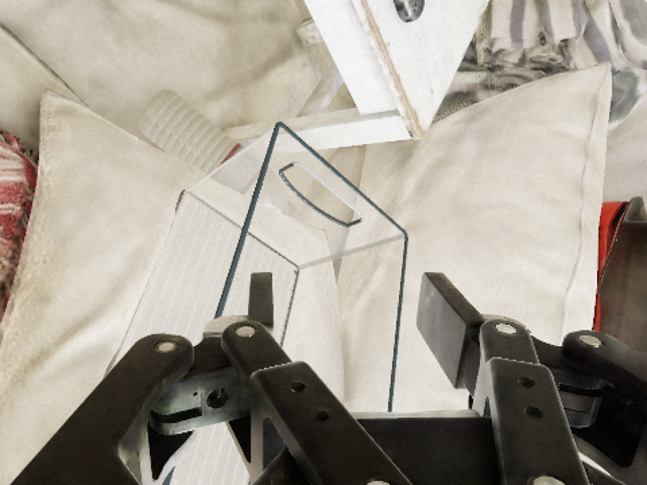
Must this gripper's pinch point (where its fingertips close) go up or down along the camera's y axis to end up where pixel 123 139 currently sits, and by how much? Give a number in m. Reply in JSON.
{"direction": "up", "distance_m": 0.104}

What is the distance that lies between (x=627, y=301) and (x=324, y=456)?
23.91 inches

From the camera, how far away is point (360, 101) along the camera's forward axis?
0.47 metres

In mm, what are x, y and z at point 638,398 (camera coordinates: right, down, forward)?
(67, 33, 109)

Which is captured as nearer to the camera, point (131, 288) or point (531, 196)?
point (131, 288)

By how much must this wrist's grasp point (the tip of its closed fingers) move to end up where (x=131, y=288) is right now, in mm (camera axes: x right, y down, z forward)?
(-142, 15, 160)

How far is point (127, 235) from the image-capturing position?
341mm

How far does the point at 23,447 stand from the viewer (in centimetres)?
27.4

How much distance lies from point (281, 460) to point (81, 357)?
26.8cm

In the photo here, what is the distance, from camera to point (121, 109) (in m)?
0.50

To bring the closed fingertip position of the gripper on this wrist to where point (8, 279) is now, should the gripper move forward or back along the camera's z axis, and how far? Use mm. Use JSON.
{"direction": "forward", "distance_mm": 156}

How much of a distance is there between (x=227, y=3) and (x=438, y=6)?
0.919 feet

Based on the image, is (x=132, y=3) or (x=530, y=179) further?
(x=530, y=179)

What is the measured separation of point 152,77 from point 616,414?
52.9 centimetres

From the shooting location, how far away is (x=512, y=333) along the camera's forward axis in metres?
0.12

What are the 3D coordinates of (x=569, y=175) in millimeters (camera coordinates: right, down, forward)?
(278, -76, 572)

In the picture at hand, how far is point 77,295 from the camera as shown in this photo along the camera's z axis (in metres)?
0.31

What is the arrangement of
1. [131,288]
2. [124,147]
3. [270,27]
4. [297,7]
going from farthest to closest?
[297,7] > [270,27] > [124,147] > [131,288]

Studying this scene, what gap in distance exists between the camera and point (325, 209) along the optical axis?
827mm

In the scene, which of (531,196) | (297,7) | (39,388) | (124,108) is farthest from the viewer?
(297,7)

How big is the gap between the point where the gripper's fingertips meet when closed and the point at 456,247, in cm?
38.9

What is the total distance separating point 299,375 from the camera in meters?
0.09

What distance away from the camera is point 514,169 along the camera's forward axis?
0.57 m

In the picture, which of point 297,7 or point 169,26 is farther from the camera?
point 297,7

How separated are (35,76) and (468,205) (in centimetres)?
45.0

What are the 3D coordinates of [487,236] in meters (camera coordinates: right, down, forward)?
(0.176, -0.007, 0.536)

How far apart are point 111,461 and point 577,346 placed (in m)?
0.11
